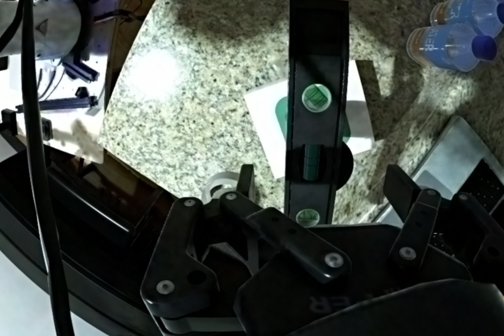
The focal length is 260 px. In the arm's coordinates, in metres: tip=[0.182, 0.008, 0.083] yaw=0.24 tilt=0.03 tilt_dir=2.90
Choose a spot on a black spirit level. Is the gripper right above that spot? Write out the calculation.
Black spirit level: pixel (315, 65)
Going straight down, the gripper lands at: (316, 162)
Offset right in the picture ≈ -0.005 m
Offset up in the picture ≈ 0.068 m
Picture right, in the arm's axes = (cos(yaw), sin(yaw)) = (cos(0.24), sin(0.24)) = (0.971, 0.238)
Picture up, in the arm's axes = (-sin(yaw), cos(yaw)) = (-0.238, 0.971)
Move = offset right × picture right + offset up × picture up = -0.005 × (0.971, 0.238) + 0.068 × (-0.238, 0.971) = (-0.021, 0.065) m
New position = tip + move = (0.182, 0.008) + (-0.021, 0.065) = (0.161, 0.073) m
Length of the move = √((-0.021)² + 0.065²) = 0.068 m
Lined up (within 0.02 m)? 0.068 ≥ 0.02, so no
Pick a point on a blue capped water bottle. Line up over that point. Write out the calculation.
Blue capped water bottle: pixel (455, 46)
Going straight down, the gripper lands at: (316, 162)
Offset right in the picture ≈ 0.193 m
Offset up in the picture ≈ 0.109 m
Picture right, in the arm's axes = (cos(yaw), sin(yaw)) = (cos(0.24), sin(0.24)) = (0.971, 0.238)
Picture up, in the arm's axes = (-sin(yaw), cos(yaw)) = (-0.238, 0.971)
Move = offset right × picture right + offset up × picture up = 0.193 × (0.971, 0.238) + 0.109 × (-0.238, 0.971) = (0.161, 0.152) m
New position = tip + move = (0.182, 0.008) + (0.161, 0.152) = (0.343, 0.160) m
Length of the move = √(0.161² + 0.152²) = 0.221 m
Lined up before the move (within 0.02 m)? 0.221 ≥ 0.02, so no
